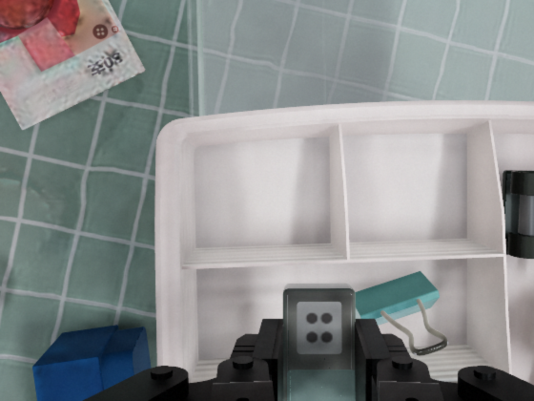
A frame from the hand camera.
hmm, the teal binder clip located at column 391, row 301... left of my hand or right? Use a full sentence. With respect to the fingers, the teal binder clip located at column 391, row 301 is located on the right.
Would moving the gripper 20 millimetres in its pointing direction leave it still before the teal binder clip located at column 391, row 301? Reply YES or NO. YES.
